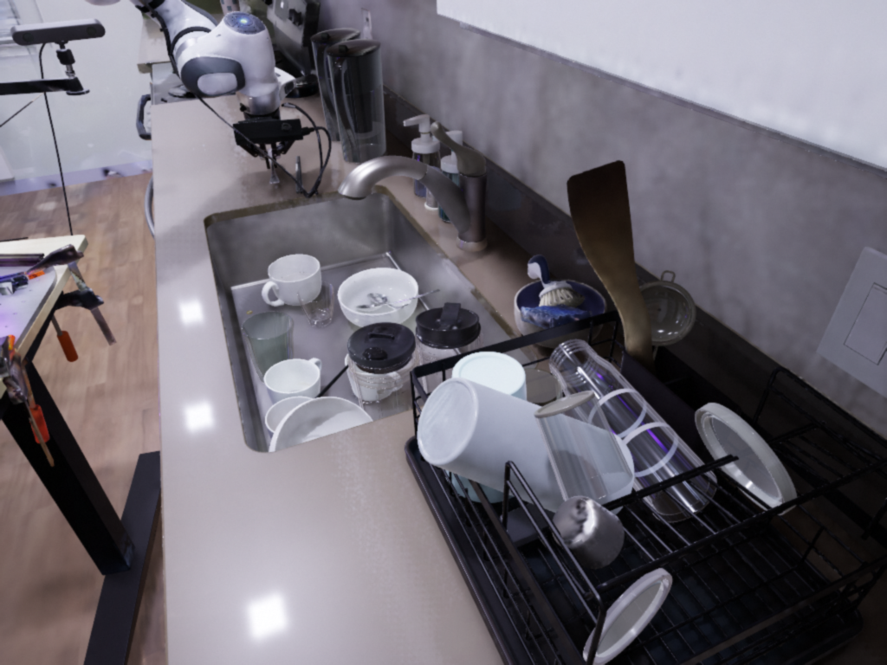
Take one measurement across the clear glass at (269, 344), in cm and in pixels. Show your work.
Actual size ~ 7.8 cm
Endpoints: (249, 352), (292, 337)
Apparent size = sqrt((292 - 249)**2 + (352 - 337)**2) = 46 px
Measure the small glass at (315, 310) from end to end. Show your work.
Actual size ~ 9.5 cm
Endpoints: (315, 281), (315, 327)
Apparent size = 327 - 281 = 46 px
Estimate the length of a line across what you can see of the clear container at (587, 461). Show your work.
Actual size ~ 7.5 cm
Endpoints: (562, 397), (602, 497)
Apparent size = sqrt((602 - 562)**2 + (497 - 397)**2) = 108 px
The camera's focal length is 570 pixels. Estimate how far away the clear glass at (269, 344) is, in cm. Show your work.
Depth = focal length * actual size / apparent size = 570 * 7.8 / 46 = 96.7 cm
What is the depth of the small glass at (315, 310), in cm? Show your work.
Depth = focal length * actual size / apparent size = 570 * 9.5 / 46 = 117.7 cm
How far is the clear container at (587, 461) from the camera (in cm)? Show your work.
Depth = focal length * actual size / apparent size = 570 * 7.5 / 108 = 39.6 cm
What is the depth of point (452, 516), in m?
0.581
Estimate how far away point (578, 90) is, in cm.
80.9
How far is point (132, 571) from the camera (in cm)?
139.3
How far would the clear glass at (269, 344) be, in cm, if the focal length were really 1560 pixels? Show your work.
Depth = focal length * actual size / apparent size = 1560 * 7.8 / 46 = 264.5 cm
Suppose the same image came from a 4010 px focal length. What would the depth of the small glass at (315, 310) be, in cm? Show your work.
Depth = focal length * actual size / apparent size = 4010 * 9.5 / 46 = 828.2 cm
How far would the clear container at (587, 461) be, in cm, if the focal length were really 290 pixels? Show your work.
Depth = focal length * actual size / apparent size = 290 * 7.5 / 108 = 20.1 cm
